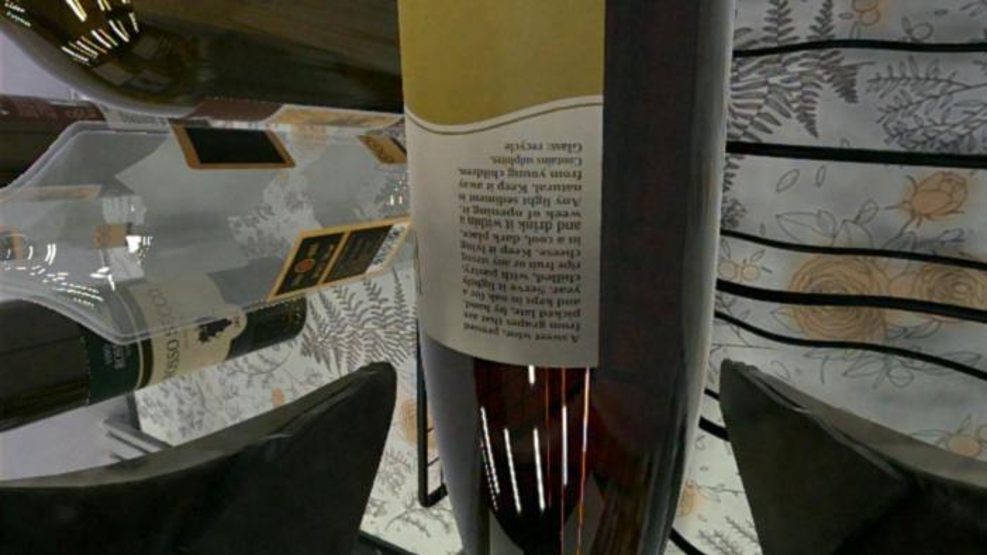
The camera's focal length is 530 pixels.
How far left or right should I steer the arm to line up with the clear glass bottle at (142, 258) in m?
With respect to the gripper tips, the lateral displacement of the clear glass bottle at (142, 258) is 0.133 meters to the left.
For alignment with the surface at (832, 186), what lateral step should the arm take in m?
Taken left-right from the claw, the surface at (832, 186) is located 0.122 meters to the right.
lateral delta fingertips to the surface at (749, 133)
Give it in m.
The left/right displacement of the surface at (749, 133) relative to the tool tip is 0.090 meters to the right.
